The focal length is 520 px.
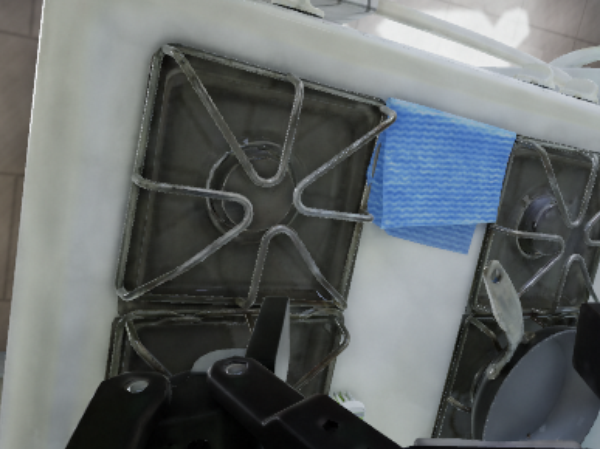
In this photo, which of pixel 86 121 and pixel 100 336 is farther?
pixel 100 336

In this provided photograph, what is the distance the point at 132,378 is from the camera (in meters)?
0.11

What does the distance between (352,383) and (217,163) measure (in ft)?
0.95

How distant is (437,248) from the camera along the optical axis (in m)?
0.57

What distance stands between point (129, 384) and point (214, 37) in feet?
1.16

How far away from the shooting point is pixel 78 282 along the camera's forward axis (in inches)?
16.59

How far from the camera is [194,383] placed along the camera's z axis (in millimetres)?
115

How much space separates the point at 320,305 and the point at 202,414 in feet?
1.37

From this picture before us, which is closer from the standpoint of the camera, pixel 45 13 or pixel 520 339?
pixel 45 13

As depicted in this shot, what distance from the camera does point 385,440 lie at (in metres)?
0.08

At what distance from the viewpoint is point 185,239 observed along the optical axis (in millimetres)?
470

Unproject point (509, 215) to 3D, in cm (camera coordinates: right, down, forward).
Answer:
(26.1, -1.1, 63.1)

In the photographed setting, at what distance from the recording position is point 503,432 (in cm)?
64.1

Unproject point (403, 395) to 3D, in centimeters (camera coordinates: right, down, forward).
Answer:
(12.4, 20.2, 61.3)

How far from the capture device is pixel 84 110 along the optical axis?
1.259ft

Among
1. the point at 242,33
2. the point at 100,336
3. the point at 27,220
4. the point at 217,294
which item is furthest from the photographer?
the point at 217,294

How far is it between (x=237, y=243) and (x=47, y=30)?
231 mm
